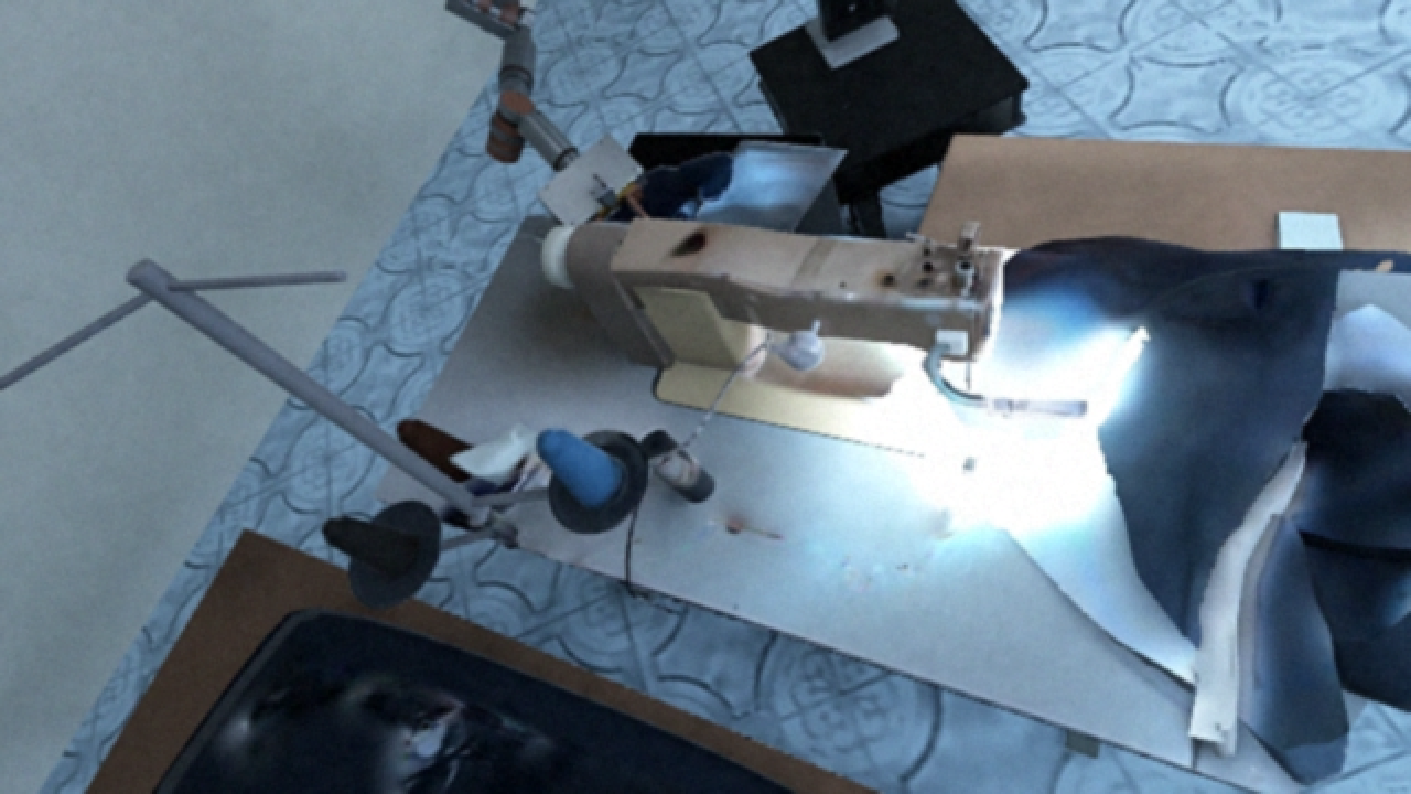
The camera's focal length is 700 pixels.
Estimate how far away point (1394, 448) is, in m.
0.607
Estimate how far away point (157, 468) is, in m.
2.025
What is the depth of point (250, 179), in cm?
211.4
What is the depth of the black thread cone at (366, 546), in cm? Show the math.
Actual span ≈ 11.8 cm
Opposite edges: (324, 536), (416, 559)
Span in the image = √((416 − 324)² + (559 − 536)²) = 95 px
Depth = focal length × actual span ÷ span in the image = 700 × 11.8 ÷ 95 = 86.9 cm
